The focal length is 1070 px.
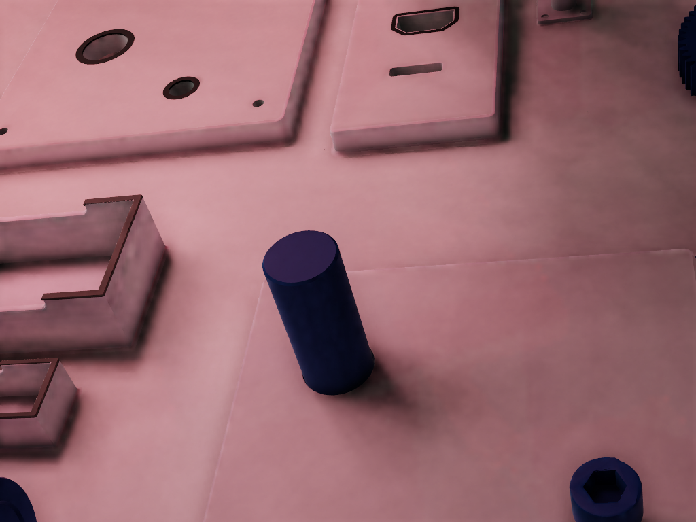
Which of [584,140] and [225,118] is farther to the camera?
[225,118]

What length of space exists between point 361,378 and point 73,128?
16.1 cm

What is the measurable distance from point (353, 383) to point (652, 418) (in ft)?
0.21

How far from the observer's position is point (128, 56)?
0.38 metres

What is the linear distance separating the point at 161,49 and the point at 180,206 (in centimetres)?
7.9

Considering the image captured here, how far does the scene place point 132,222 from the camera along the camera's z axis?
29.0 centimetres

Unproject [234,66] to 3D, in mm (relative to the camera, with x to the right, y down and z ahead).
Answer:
(-38, -65, 357)

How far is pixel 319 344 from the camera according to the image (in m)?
0.23

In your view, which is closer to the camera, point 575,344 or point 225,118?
point 575,344

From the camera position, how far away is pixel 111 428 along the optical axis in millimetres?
266

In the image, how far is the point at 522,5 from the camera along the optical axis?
1.189 ft

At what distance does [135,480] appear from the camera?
0.828ft

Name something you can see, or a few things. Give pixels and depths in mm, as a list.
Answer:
- blue cylinder (296, 283): 216 mm

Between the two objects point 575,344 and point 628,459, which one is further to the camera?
point 575,344

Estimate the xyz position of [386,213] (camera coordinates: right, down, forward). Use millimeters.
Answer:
(11, -13, 301)

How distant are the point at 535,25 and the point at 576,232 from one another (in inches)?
3.97

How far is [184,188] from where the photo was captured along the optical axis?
330 millimetres

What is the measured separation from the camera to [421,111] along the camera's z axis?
12.48 inches
